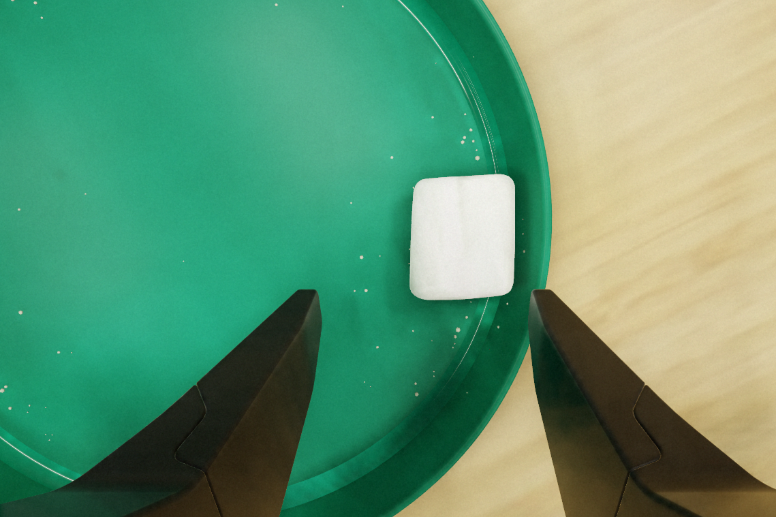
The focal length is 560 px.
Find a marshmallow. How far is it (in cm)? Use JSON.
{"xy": [447, 252], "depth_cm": 13.3}
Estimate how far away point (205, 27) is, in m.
0.147
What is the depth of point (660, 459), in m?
0.075
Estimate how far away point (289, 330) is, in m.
0.104
